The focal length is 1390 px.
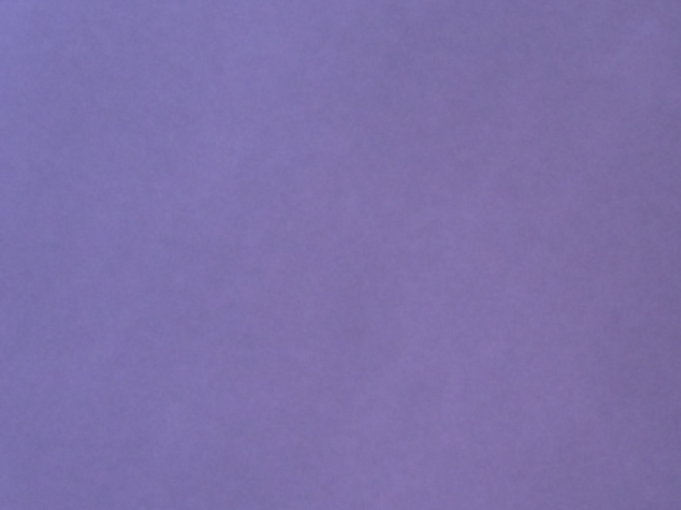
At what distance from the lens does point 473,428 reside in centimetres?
9.8

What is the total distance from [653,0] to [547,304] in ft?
0.073

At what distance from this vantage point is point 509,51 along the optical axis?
0.095 meters

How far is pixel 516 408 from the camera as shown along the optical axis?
0.321 ft

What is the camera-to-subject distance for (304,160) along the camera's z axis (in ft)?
0.317

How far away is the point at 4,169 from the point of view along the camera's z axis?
0.097 m

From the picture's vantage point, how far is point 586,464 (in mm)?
98

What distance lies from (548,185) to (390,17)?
0.052 feet

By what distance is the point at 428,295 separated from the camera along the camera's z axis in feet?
0.319

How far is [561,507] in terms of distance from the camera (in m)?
0.098

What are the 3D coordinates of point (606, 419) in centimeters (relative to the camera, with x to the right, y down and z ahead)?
(1.9, 1.2, 9.8)

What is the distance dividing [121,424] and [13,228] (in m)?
0.015

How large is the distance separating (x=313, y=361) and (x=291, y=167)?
0.014 metres

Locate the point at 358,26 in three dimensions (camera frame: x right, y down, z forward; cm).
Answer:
(0.1, -1.6, 9.5)

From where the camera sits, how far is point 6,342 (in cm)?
9.8

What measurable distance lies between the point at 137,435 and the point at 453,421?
0.022m

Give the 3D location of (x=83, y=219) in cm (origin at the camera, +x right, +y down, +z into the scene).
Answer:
(-1.8, -0.2, 9.7)
